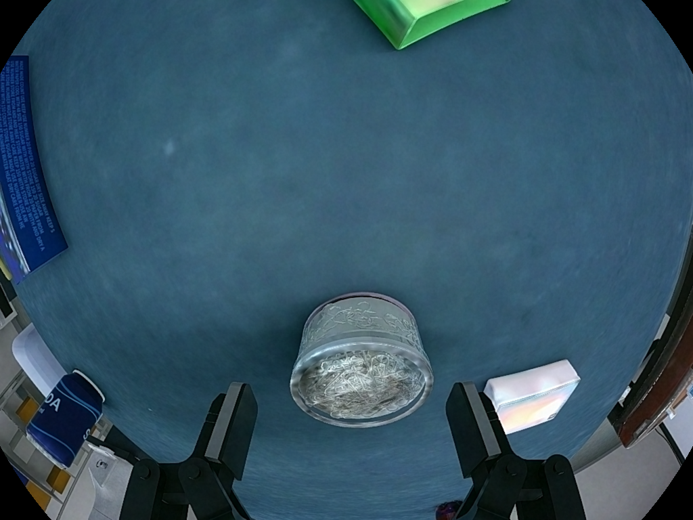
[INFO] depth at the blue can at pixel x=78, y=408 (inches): 6.0
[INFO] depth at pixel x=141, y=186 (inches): 4.0
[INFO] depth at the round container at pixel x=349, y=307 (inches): 4.4
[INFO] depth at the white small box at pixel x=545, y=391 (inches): 5.1
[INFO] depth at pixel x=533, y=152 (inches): 3.6
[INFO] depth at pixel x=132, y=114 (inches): 3.4
